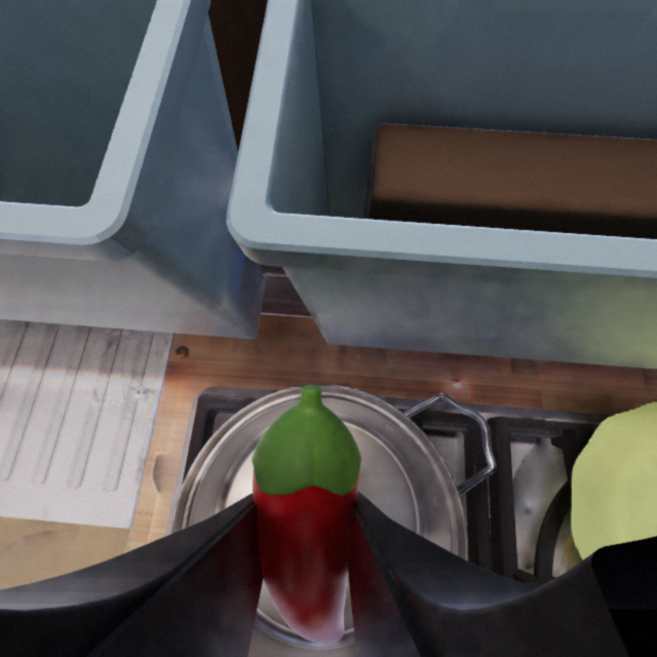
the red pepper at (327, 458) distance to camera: 8 centimetres
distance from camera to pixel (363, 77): 7 centimetres
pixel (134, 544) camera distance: 18 centimetres
